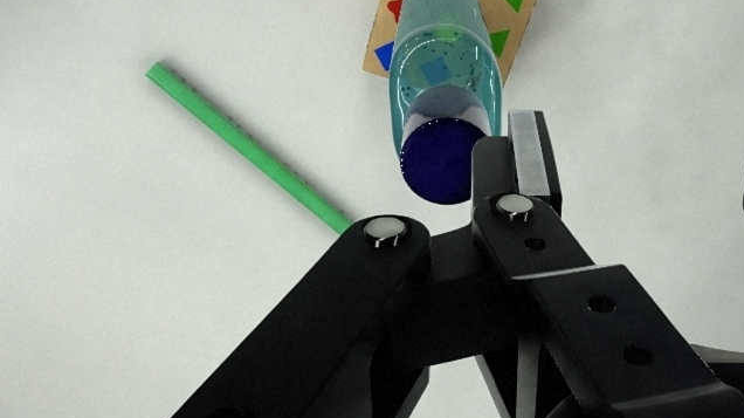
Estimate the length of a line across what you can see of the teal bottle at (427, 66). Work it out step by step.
Actual span: about 2.9 cm
Opposite edges: (389, 70), (496, 61)
Apparent span = sqrt((496 - 389)^2 + (70 - 61)^2) = 107 px
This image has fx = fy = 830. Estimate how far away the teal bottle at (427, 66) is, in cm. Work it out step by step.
Distance = focal length * actual span / apparent span = 830 * 2.9 / 107 = 22.5 cm
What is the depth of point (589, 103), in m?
0.375
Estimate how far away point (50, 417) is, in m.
0.423
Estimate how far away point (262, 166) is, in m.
0.369
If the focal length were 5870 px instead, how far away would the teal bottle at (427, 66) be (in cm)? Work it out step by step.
Distance = focal length * actual span / apparent span = 5870 * 2.9 / 107 = 159.1 cm
